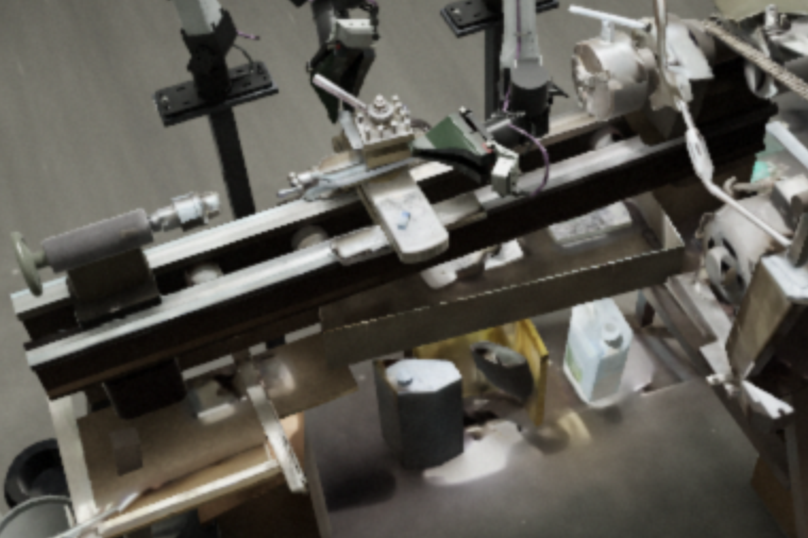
Is the white plastic jug located at (592, 377) or is the grey tailstock the farther one from the camera? The white plastic jug
Measured side to side, is the grey canister located at (430, 439) larger than 0.36 metres? Reply YES or NO. NO
Identify whichever of the lathe carriage and the grey canister located at (430, 439) lies farther from the camera. The grey canister
